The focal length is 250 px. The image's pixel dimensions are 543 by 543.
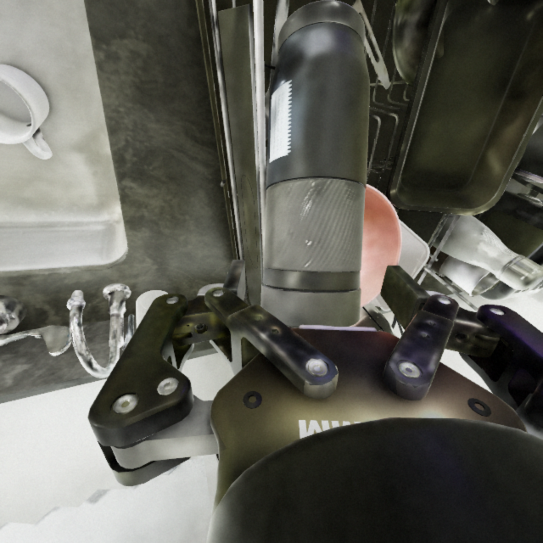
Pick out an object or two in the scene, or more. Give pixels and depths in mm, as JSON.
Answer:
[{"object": "grey tumbler", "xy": [333, 47], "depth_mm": 153}]

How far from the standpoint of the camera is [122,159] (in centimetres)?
29.2

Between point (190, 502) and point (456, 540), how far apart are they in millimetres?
232

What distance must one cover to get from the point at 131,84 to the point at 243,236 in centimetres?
19.3

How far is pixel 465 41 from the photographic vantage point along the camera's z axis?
235mm

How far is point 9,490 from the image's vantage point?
0.273 metres

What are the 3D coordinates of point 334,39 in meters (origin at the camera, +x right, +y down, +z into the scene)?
(0.039, -0.143, 0.154)

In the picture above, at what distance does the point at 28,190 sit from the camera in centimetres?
39.6

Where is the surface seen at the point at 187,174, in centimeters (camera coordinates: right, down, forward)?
(-11.2, -12.8, 33.1)

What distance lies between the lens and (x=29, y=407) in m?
0.333

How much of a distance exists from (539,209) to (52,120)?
3.153 ft

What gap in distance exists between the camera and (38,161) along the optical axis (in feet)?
1.241

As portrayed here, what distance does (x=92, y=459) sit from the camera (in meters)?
0.306

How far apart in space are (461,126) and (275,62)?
20.6 centimetres

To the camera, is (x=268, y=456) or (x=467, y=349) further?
(x=467, y=349)

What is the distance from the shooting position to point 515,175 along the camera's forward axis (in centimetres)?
54.5

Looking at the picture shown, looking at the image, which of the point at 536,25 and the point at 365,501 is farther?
the point at 536,25
